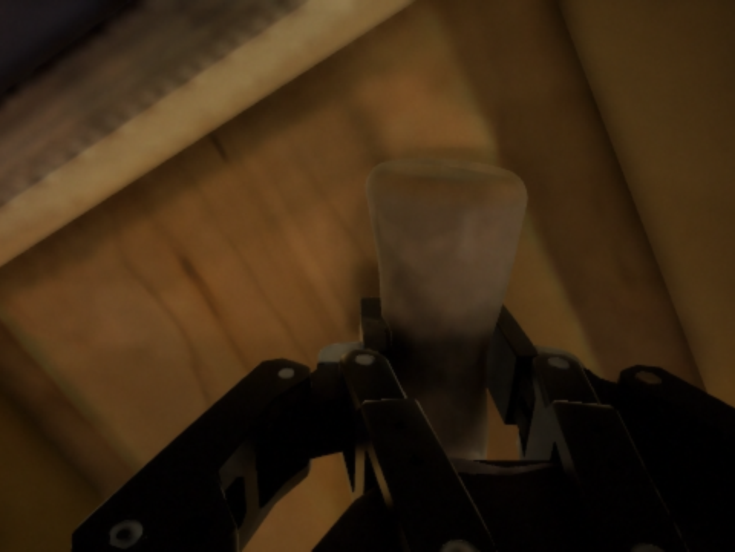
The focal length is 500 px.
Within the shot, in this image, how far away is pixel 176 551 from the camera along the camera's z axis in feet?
0.225

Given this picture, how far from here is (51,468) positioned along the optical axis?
19.3 cm

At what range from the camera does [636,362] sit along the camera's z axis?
195 mm

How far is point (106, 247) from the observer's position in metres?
0.172

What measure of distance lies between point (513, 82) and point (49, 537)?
0.228 metres

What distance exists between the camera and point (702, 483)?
11.1cm

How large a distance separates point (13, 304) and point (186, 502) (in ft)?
0.479

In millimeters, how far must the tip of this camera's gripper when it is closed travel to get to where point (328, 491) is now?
95

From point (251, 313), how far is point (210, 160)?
0.057 metres

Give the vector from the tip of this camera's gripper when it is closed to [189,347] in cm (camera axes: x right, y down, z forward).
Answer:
(-8.8, 1.0, 1.9)

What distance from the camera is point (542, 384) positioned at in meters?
0.113

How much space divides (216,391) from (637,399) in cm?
14.5

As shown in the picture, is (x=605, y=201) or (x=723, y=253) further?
(x=605, y=201)

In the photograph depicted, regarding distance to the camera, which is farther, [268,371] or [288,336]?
[288,336]

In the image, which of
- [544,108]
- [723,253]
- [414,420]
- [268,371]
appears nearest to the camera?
[414,420]

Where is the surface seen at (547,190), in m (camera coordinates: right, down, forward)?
(0.060, -0.029, 0.171)

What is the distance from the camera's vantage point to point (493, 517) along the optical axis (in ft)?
0.265

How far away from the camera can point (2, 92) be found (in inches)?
2.73

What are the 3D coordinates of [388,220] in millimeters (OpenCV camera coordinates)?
(5, -14, 125)

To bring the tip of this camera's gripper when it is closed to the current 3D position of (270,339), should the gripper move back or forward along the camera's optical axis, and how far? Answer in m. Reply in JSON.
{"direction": "forward", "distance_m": 0.019}

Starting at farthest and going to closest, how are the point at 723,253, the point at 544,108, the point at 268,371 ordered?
the point at 544,108 → the point at 723,253 → the point at 268,371

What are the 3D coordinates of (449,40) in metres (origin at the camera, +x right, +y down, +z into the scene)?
(0.025, -0.072, 0.154)

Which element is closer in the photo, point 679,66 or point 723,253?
point 679,66

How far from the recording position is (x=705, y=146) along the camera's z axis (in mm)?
122

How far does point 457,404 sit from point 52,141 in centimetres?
11.6

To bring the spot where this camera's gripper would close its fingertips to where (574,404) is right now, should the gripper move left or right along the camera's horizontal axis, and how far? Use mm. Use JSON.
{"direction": "right", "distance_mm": 21}
